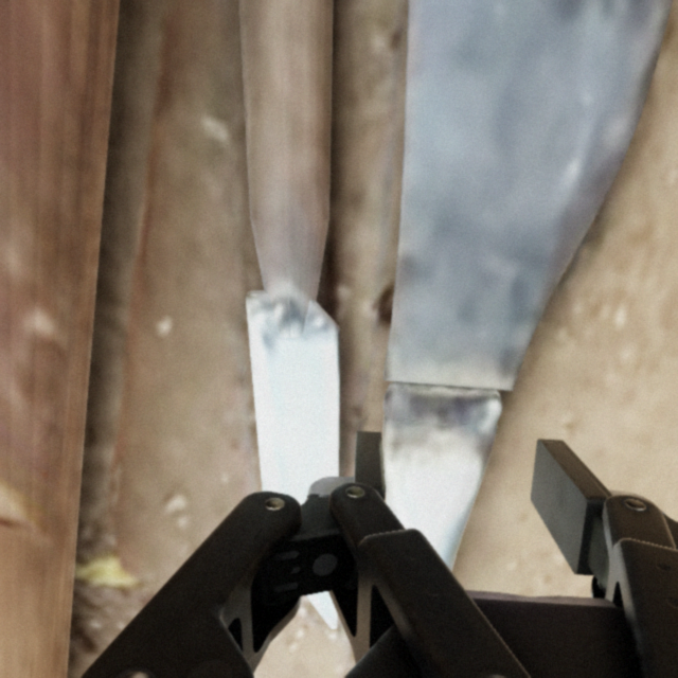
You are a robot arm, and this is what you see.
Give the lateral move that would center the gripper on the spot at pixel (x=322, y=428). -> left by 4.6cm
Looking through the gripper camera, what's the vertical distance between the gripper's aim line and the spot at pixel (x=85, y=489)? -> down by 3.5cm
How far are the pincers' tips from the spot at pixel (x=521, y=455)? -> around 5.5cm
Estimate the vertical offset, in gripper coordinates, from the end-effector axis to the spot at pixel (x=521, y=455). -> down by 1.7cm
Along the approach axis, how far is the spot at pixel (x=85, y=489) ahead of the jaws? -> around 3.5cm
